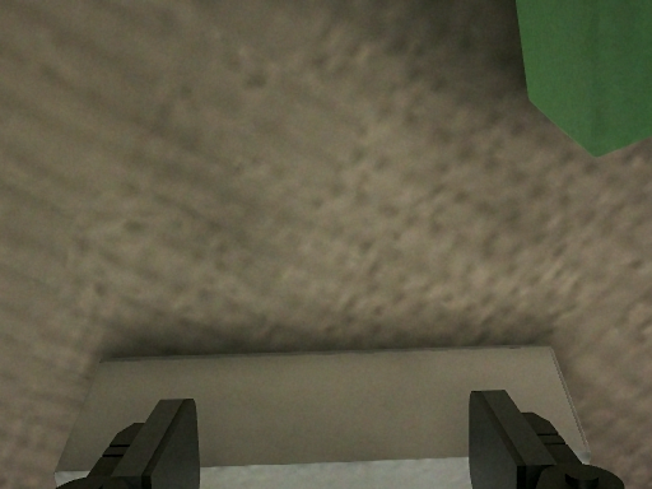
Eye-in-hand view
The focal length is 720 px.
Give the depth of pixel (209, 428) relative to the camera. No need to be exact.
approx. 7 in
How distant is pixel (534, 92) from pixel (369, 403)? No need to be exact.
approx. 3 in
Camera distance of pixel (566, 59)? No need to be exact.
approx. 5 in
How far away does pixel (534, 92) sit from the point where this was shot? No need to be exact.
approx. 6 in
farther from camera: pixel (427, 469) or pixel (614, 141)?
pixel (427, 469)
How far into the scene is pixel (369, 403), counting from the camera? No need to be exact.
approx. 7 in
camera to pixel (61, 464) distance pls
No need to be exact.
approx. 7 in
